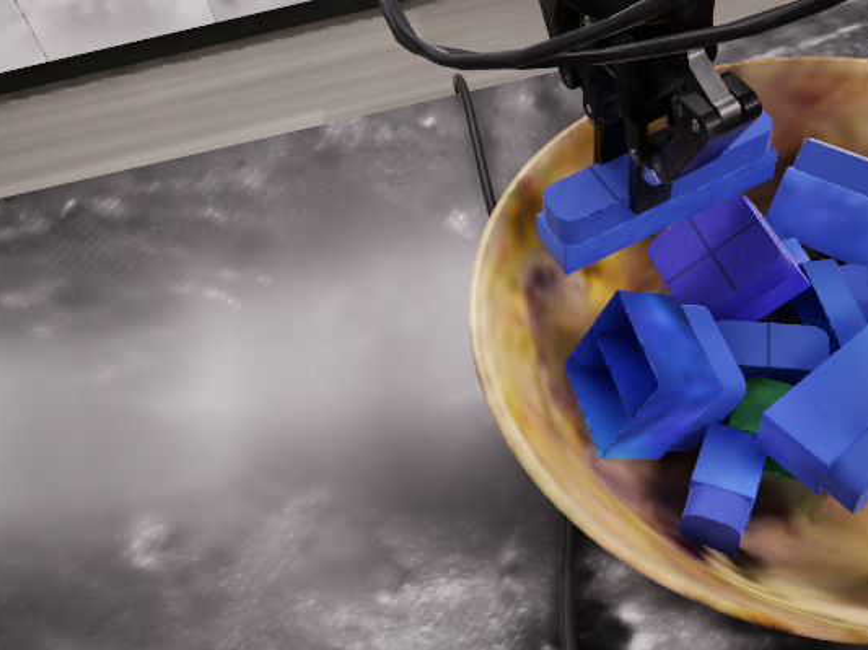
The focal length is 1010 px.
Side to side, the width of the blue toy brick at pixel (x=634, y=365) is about 0.083 meters.
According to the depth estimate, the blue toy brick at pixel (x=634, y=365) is 0.528 meters from the camera.
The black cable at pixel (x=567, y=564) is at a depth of 0.513 meters.
